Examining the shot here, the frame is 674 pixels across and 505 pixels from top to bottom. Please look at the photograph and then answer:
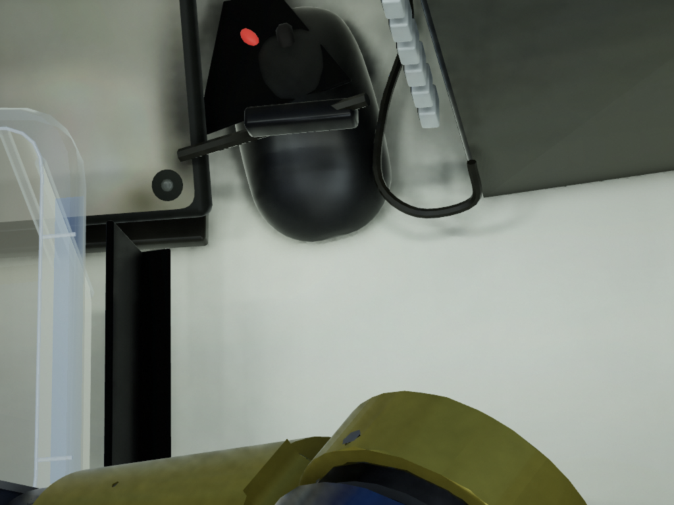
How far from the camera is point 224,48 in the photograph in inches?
39.17

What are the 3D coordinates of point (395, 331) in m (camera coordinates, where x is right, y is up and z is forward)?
(0.024, -0.032, 0.964)

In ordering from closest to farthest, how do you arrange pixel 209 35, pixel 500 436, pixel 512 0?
pixel 500 436 → pixel 512 0 → pixel 209 35

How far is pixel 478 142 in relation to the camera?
0.934 meters

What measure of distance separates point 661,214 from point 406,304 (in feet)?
0.363

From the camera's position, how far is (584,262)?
0.963m

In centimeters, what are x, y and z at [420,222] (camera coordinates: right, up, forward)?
(3.5, 1.2, 98.0)

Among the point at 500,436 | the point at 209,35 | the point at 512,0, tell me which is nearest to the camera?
the point at 500,436

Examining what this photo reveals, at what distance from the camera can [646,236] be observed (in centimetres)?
96.3

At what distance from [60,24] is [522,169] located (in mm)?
197

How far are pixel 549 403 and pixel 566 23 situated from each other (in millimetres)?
169

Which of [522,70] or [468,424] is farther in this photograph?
[522,70]

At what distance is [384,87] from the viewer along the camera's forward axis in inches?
39.62

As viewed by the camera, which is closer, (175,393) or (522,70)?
(522,70)

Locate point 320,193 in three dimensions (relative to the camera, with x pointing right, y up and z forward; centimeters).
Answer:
(-0.7, 2.4, 96.7)

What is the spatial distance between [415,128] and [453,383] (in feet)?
0.378

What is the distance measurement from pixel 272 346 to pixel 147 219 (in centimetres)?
7.3

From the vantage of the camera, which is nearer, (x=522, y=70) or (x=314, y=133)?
(x=522, y=70)

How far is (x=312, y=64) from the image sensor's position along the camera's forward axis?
38.55 inches

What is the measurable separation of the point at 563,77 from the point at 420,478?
1.512ft

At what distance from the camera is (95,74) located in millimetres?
962

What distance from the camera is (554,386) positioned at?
3.099 feet

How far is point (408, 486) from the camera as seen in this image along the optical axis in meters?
0.451
